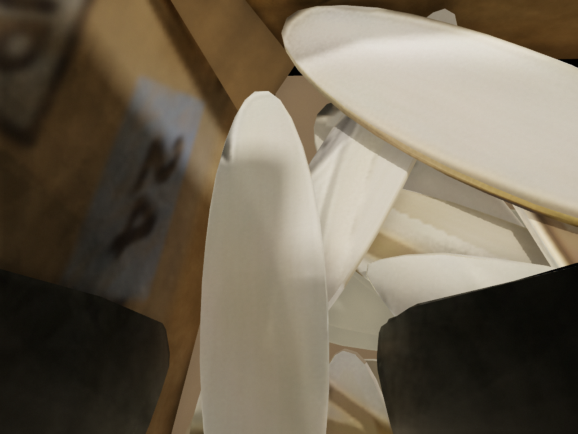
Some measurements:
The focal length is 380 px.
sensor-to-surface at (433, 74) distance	8.5 cm.
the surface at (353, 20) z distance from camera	9.4 cm.
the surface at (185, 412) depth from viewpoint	11.8 cm.
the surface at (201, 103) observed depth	10.5 cm.
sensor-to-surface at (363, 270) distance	8.7 cm.
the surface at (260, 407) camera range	7.8 cm.
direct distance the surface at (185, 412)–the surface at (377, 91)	10.9 cm.
